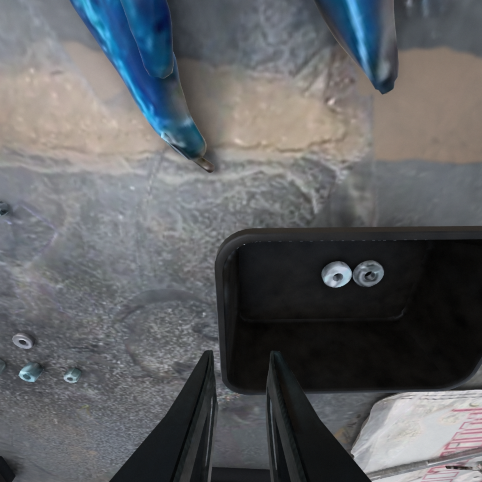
What is the lateral distance, with direction, from the gripper tips to pixel (x=422, y=323)?
[a] right 0.147 m
[b] left 0.147 m
a
Identify whether the washer at (x=18, y=341) is left or right of the gripper in the image.
[a] right
[b] left
b
Determine the left-right offset of the hex nut at (x=26, y=374) from the fingertips.
[a] right 0.217 m
[b] left 0.217 m
b
Left or right of the gripper: pixel (x=434, y=113)?
[a] left
[b] right
b
